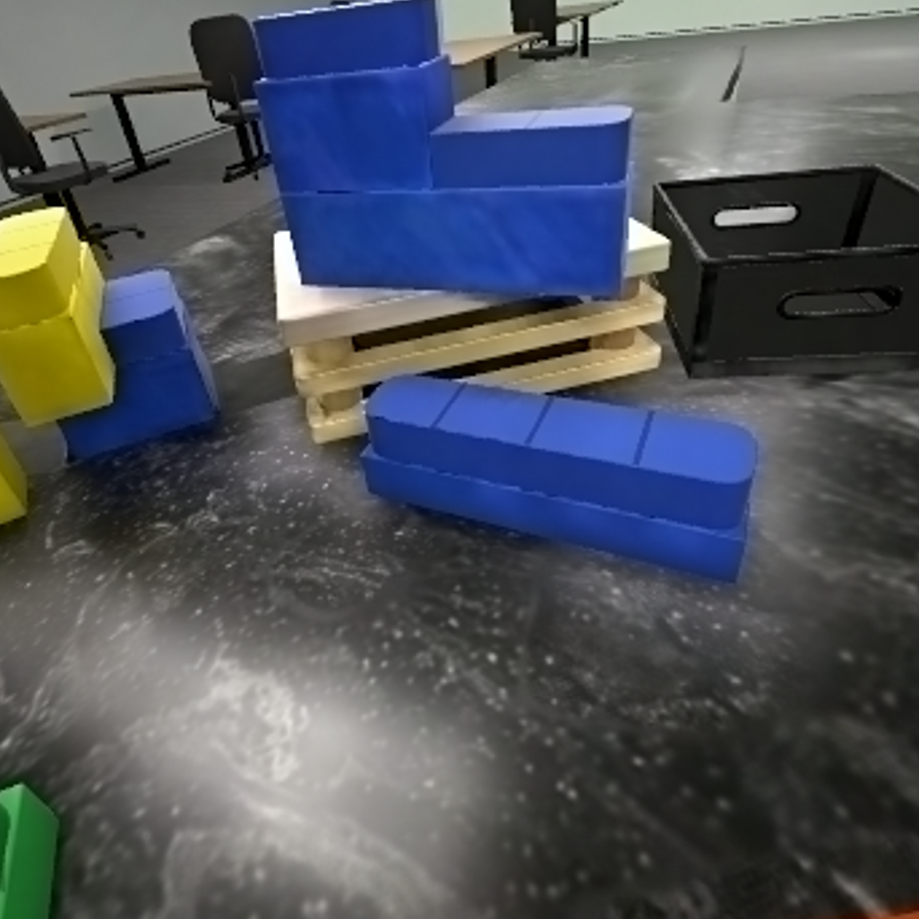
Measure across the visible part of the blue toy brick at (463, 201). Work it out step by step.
Real span: about 12.6 cm
Edges: (282, 201), (631, 201)
Span in the image = 631 - 282 = 349 px
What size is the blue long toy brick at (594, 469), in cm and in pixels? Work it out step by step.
Real span: about 12.0 cm
Edges: (365, 412), (749, 508)
Span in the image = sqrt((749 - 365)^2 + (508 - 412)^2) = 396 px
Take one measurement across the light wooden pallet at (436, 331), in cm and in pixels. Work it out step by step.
Real span: about 15.4 cm
Edges: (282, 337), (649, 323)
Span in the image = sqrt((649 - 282)^2 + (337 - 323)^2) = 367 px
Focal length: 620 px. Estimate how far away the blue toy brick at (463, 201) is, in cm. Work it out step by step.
Distance from the camera = focal length * real span / span in the image = 620 * 12.6 / 349 = 22.4 cm
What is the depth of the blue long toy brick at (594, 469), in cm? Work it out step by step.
Distance from the camera = focal length * real span / span in the image = 620 * 12.0 / 396 = 18.8 cm
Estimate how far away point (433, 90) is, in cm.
20.5
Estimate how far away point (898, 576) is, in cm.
17.8
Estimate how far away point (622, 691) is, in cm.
16.0
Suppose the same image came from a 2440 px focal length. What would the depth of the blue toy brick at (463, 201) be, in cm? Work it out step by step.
Distance from the camera = focal length * real span / span in the image = 2440 * 12.6 / 349 = 88.1 cm
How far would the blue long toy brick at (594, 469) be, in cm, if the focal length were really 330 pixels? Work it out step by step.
Distance from the camera = focal length * real span / span in the image = 330 * 12.0 / 396 = 10.0 cm
